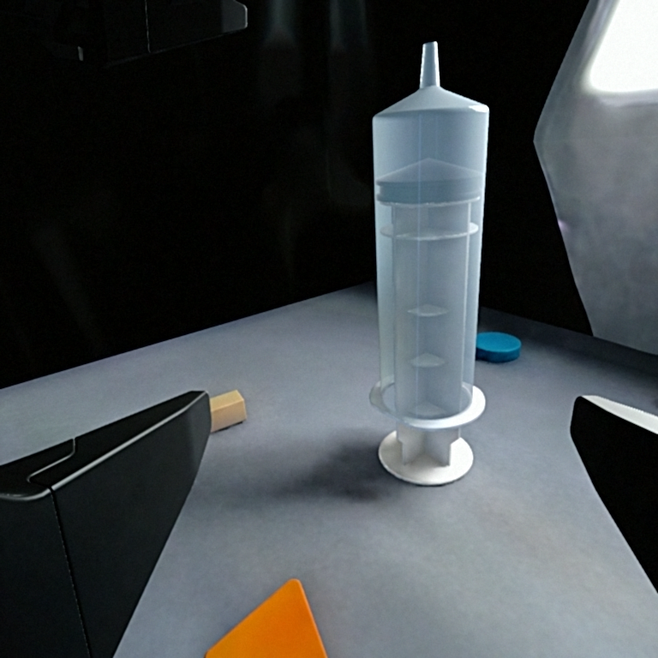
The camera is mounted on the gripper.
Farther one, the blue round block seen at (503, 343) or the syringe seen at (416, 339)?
the blue round block
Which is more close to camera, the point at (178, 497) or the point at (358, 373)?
the point at (178, 497)
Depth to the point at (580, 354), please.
507 millimeters
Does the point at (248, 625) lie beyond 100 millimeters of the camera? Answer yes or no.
yes
